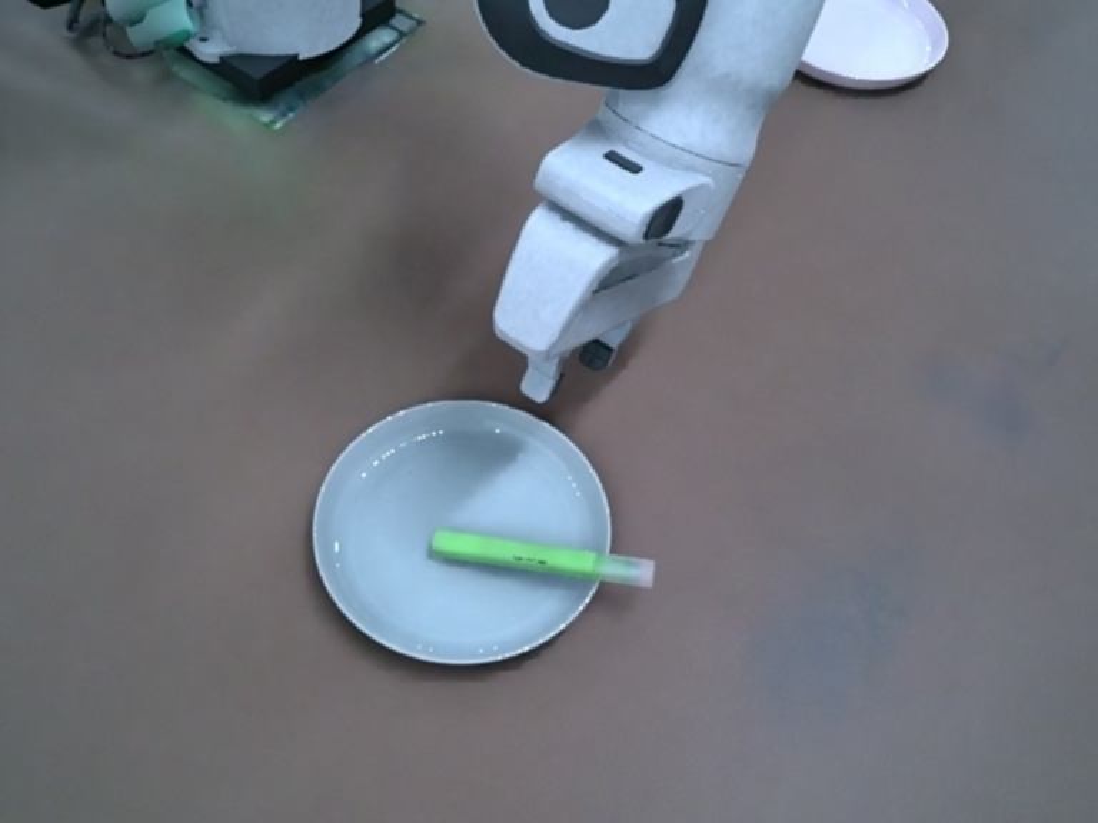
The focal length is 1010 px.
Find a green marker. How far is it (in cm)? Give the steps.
Position in the image: (456, 546)
Edge pixels: (431, 541), (593, 565)
Size in pixels = √((593 − 431)² + (565 − 541)²) = 164 px
Real size ≈ 10.1 cm
Distance = focal length × real size / size in pixels = 1010 × 10.1 / 164 = 62.2 cm
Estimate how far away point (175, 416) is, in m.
0.681
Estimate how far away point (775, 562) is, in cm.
65.4
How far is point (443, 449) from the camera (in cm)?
67.7
